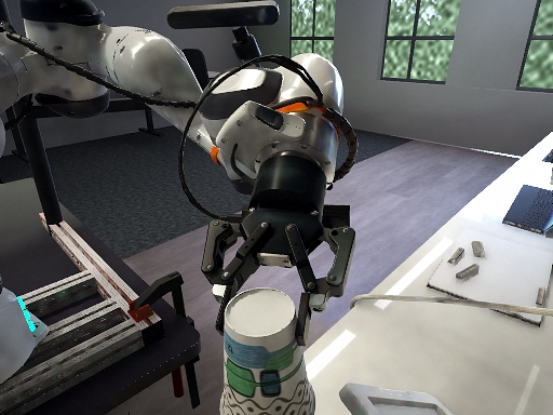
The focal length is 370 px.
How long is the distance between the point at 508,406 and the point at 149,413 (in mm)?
1350

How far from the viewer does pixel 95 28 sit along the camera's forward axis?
0.620m

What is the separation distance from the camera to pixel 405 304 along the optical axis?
0.729 m

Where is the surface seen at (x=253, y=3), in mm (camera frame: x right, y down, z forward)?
(-36, -319, 586)

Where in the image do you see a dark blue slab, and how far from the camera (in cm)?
(527, 202), 113.9 cm

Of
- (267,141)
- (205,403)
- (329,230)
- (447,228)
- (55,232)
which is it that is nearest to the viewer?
(329,230)

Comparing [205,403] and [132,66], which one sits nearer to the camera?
[132,66]

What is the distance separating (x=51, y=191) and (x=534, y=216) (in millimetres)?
1301

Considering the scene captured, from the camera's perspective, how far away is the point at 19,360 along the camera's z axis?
530 millimetres

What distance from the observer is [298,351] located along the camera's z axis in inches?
11.90

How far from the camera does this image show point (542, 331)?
66.1 cm

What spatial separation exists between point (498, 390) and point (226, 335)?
478mm

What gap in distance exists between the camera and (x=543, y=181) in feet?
4.432

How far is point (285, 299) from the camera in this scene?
313mm

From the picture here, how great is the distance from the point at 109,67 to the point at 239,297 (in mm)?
489

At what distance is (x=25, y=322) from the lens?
549mm

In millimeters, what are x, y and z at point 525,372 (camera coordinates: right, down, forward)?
(386, 256, 580)
